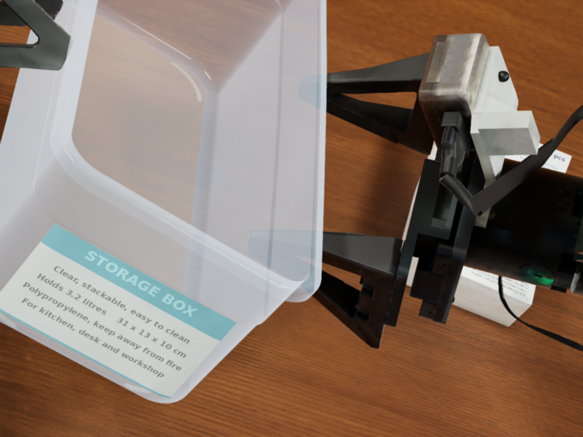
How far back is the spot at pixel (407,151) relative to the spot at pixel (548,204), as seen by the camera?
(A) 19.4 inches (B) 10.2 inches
B
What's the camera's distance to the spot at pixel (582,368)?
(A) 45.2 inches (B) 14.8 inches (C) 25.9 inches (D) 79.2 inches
A
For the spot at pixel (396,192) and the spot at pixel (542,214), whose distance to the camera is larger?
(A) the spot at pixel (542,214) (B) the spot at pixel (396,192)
B
